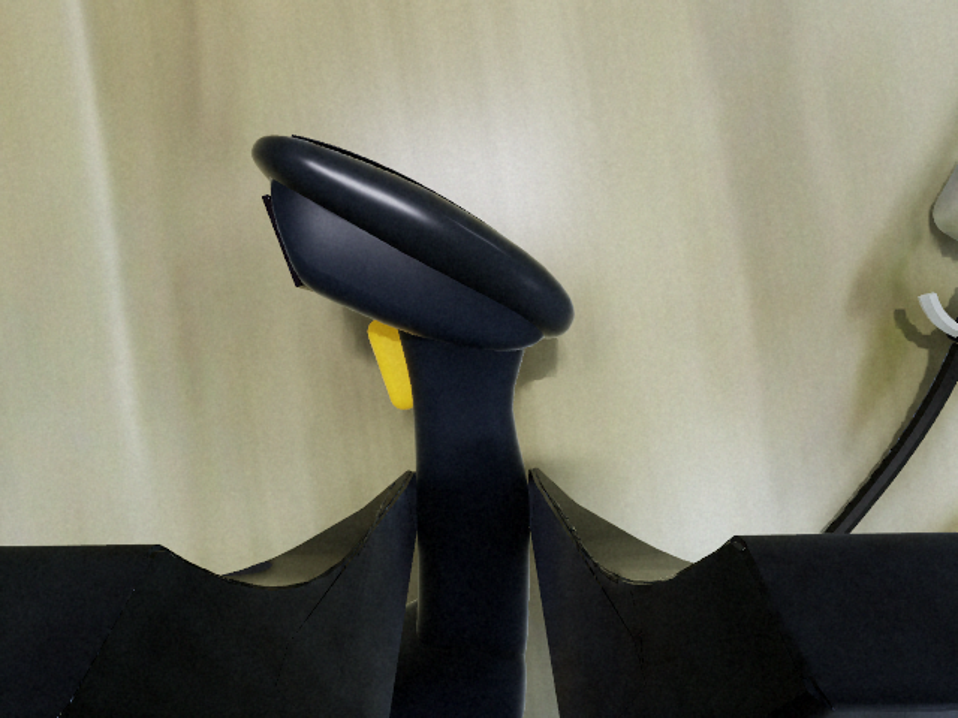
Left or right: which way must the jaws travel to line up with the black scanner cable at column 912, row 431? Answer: right
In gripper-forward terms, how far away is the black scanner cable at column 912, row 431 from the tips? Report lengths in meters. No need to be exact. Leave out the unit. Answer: 0.02
